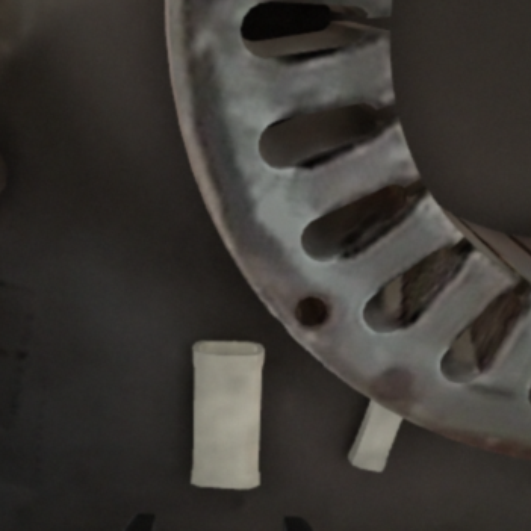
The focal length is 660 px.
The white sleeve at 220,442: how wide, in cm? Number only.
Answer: 1.2
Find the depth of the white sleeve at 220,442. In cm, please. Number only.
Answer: 12.7
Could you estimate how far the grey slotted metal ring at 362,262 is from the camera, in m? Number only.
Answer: 0.088
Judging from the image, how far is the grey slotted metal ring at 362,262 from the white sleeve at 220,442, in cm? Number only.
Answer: 5.6
